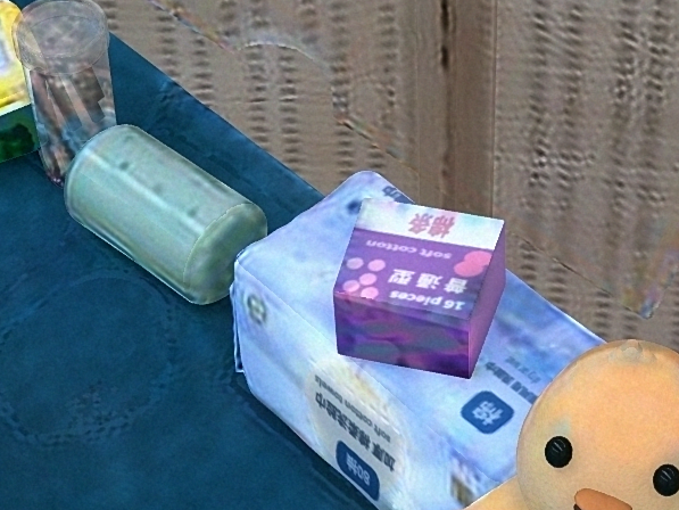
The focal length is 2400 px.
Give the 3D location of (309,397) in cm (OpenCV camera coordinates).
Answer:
(-1.5, 7.2, 121.5)

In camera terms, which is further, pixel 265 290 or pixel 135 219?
pixel 135 219

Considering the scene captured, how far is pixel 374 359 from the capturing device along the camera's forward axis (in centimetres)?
115.0

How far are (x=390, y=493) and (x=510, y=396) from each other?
99 mm

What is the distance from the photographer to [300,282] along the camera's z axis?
1.19 meters

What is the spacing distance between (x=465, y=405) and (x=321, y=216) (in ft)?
0.48

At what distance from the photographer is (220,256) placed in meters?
1.31

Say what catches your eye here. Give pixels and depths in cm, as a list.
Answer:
- light green cylinder (125,179): 131.4 cm
- small purple box (453,281): 112.2 cm

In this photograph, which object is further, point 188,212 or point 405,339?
point 188,212

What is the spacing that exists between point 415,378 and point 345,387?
0.04 metres

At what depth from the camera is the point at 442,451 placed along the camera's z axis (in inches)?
44.24

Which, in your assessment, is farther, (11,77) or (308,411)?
(11,77)

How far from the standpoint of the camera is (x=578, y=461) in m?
1.01

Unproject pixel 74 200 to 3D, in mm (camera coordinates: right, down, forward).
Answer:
(-148, -30, 1336)

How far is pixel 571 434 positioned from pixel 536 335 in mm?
156

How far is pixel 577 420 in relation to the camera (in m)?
1.01

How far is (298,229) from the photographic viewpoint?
1.22m

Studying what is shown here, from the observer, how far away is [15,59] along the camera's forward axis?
1.39 meters
